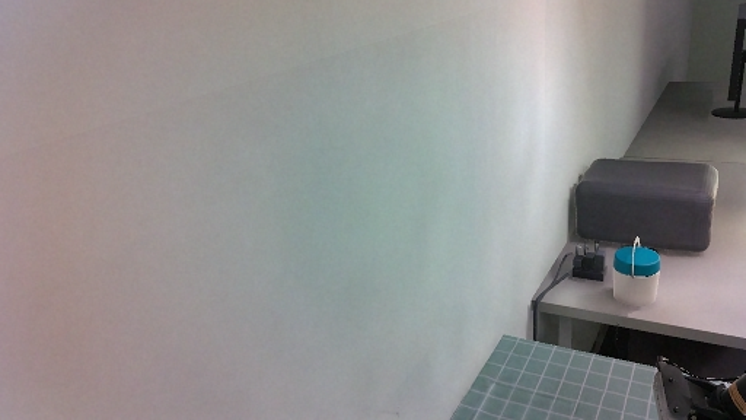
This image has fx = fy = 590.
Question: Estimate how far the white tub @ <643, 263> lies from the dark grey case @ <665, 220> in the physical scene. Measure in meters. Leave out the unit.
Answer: 0.29

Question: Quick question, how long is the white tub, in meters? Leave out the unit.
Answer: 0.16

